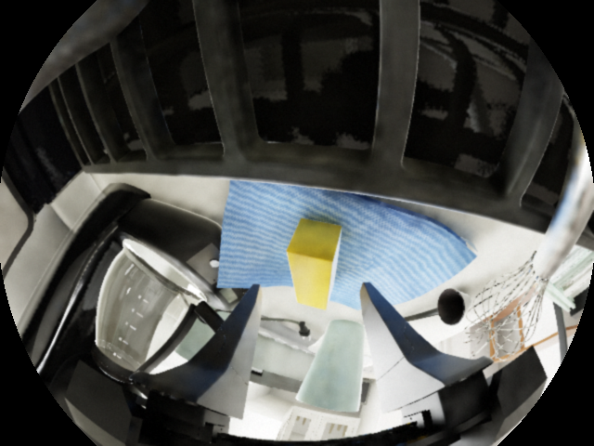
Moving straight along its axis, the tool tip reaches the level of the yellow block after 1.3 cm.
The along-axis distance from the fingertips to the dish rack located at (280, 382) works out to 2.6 cm.
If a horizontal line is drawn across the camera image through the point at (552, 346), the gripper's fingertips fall above it.
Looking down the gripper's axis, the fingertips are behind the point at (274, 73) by 2.6 cm.
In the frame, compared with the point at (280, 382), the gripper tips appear higher.
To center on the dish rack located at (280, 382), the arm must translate left.
